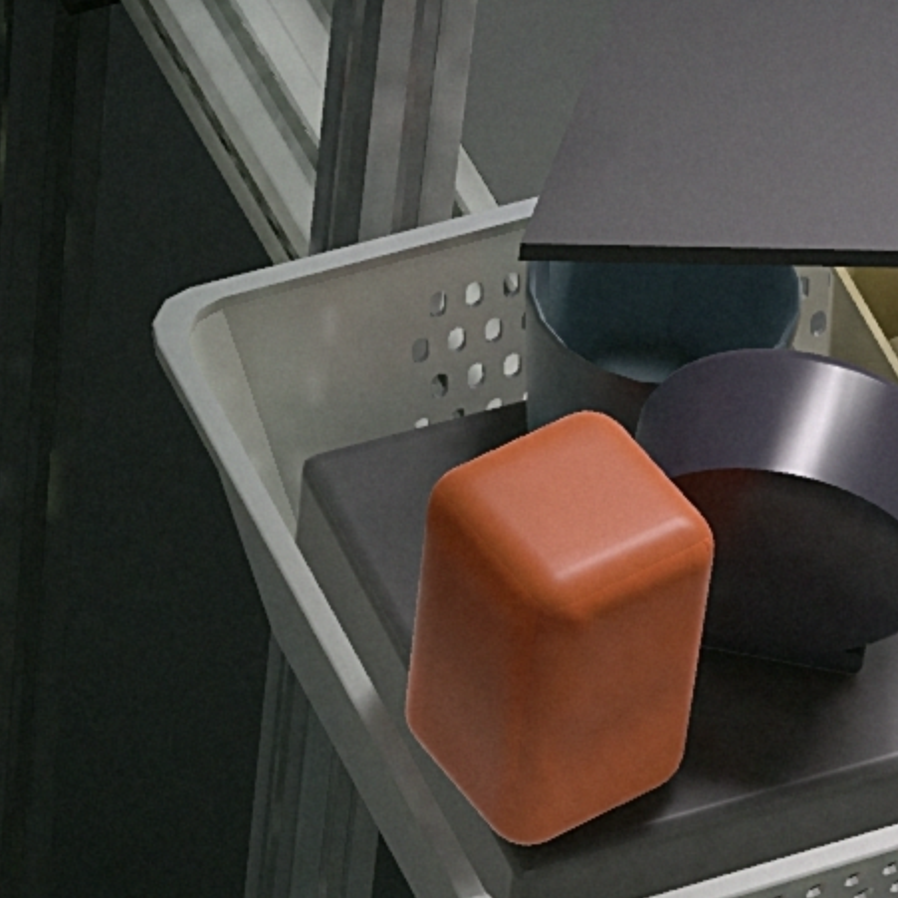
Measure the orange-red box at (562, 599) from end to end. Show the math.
Actual span ≈ 11.6 cm
Edge pixels: (535, 843), (583, 412)
Span in pixels = √((583 − 535)² + (843 − 412)²) = 434 px
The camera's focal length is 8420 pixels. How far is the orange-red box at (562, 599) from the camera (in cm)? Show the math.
Distance from the camera = focal length × actual span ÷ span in pixels = 8420 × 11.6 ÷ 434 = 225.1 cm
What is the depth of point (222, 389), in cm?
231.1
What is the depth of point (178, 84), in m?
2.523
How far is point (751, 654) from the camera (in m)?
2.267
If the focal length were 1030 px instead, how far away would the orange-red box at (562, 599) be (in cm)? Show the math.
Distance from the camera = focal length × actual span ÷ span in pixels = 1030 × 11.6 ÷ 434 = 27.5 cm
